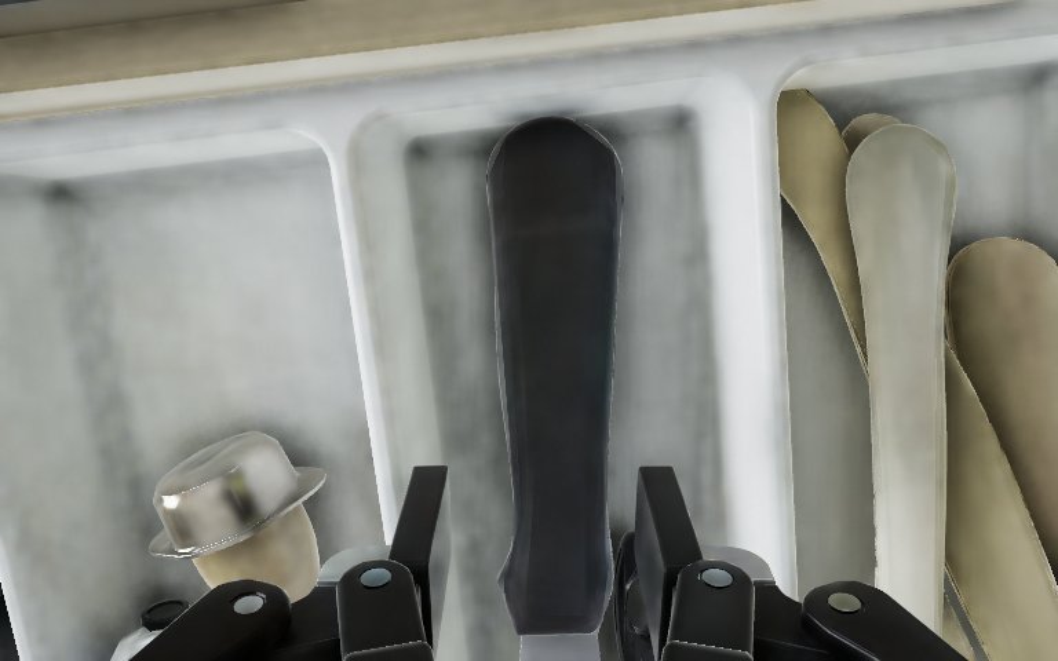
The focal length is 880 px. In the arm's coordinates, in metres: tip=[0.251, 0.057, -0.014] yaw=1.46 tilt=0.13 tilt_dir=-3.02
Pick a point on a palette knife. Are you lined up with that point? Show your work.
Palette knife: pixel (537, 189)
Going straight down, the gripper lands at: (543, 443)
Gap right in the picture ≈ -0.002 m
Gap up in the picture ≈ 0.063 m
Picture right, in the arm's axes = (cos(yaw), sin(yaw)) = (cos(1.46), sin(1.46)) = (0.111, 0.994)
Picture up, in the arm's axes = (-sin(yaw), cos(yaw)) = (-0.994, 0.111)
Move = gap right × picture right + gap up × picture up = -0.002 × (0.111, 0.994) + 0.063 × (-0.994, 0.111) = (-0.063, 0.005) m
Goal = tip + move = (0.251, 0.057) + (-0.063, 0.005) = (0.188, 0.062) m
Length of the move = √((-0.063)² + 0.005²) = 0.063 m
Lined up (within 0.02 m)? 0.063 ≥ 0.02, so no
